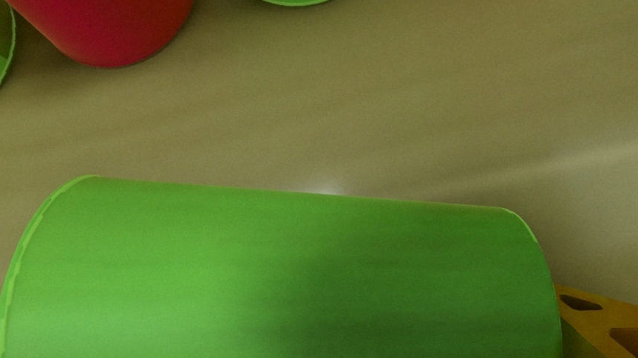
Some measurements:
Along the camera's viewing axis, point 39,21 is six inches out.
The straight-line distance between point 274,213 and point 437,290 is one inch.
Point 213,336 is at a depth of three inches.
